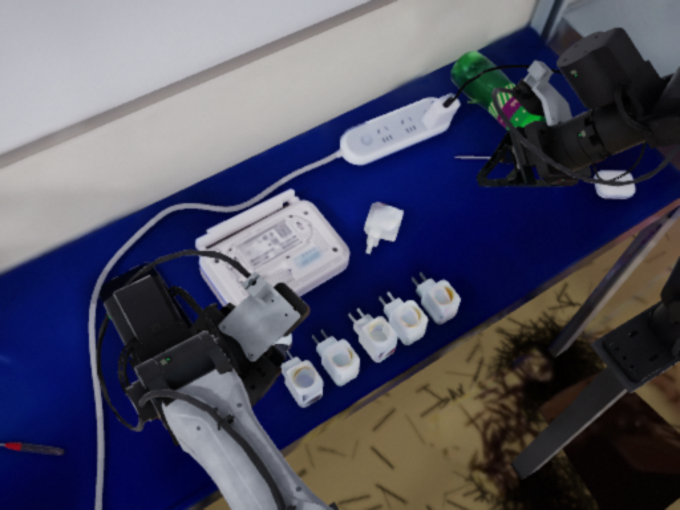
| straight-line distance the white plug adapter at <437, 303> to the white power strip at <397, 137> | 0.29 m |
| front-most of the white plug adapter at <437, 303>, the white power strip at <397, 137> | The white plug adapter |
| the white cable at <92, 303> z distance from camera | 0.99 m |
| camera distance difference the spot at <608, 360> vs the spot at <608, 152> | 0.17 m |
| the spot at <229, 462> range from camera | 0.53 m |
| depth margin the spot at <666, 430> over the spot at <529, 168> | 0.84 m |
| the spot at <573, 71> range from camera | 0.79 m |
